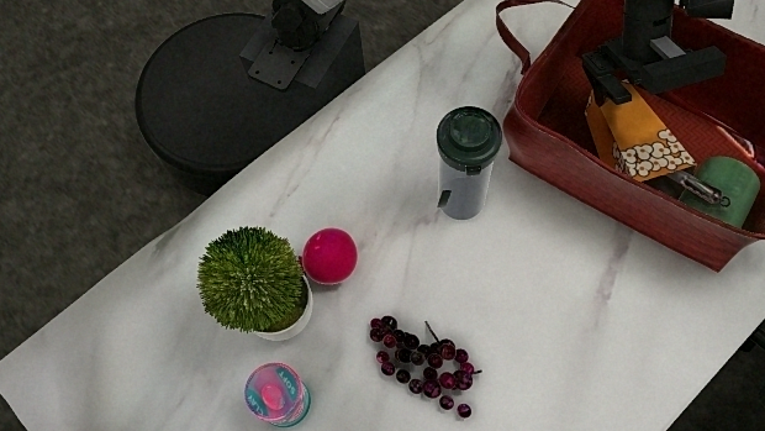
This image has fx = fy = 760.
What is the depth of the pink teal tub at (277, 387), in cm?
86.3
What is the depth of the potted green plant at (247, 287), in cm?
84.9
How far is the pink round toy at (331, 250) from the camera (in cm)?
99.6
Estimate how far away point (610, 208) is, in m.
1.04
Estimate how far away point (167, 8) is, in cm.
213.7
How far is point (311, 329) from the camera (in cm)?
101.4
